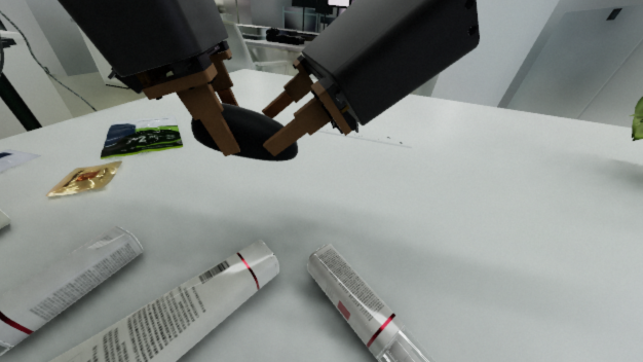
| sensor-to-point at (492, 172) distance (centimeters) | 43.0 |
| the face mask packet at (154, 135)–the gold sachet at (74, 185) distance (centimeters) | 15.4 |
| point-to-point distance the white squeeze tube at (149, 337)–the white cosmetic bottle at (337, 287) (centimeters) | 13.7 |
| camera-nearest of the face mask packet at (154, 135) and the gold sachet at (74, 185) | gold sachet |
| the small white sample packet at (13, 159) camera distance (centimeters) | 31.0 |
| Distance (the small white sample packet at (13, 159), the point at (484, 324)) (centimeters) | 64.5 |
| the point at (484, 324) camera distance (centimeters) | 19.5 |
| the white squeeze tube at (149, 337) range from camera (centimeters) | 14.1 |
